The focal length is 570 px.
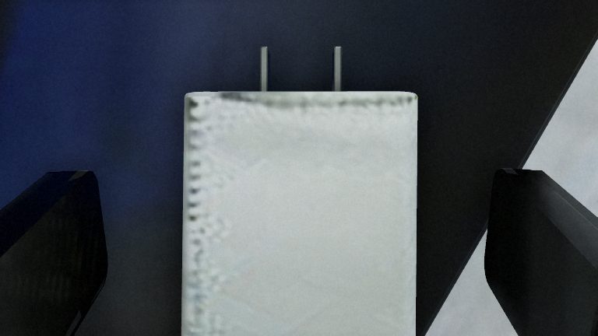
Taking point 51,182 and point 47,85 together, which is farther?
point 47,85

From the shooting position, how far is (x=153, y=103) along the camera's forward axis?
0.113 m

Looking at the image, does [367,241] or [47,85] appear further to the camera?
[47,85]

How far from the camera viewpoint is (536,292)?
0.080 meters

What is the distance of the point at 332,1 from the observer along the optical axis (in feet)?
0.355

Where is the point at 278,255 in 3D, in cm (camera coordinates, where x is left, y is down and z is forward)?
(0.3, 1.4, 8.9)

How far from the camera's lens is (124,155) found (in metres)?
0.115

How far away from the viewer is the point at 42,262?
7.7 centimetres

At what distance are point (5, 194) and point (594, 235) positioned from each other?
0.107 m

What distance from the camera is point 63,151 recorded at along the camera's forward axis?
115mm

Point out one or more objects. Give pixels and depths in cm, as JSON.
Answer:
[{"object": "white charger", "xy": [324, 264], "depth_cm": 8.8}]

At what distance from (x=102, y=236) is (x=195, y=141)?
27 millimetres

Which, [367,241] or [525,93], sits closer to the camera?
[367,241]

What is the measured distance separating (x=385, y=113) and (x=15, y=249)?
0.180 ft

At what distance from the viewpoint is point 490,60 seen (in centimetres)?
11.0

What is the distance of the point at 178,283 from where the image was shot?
0.392ft

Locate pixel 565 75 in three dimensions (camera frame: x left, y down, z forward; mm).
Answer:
(-51, -18, 110)
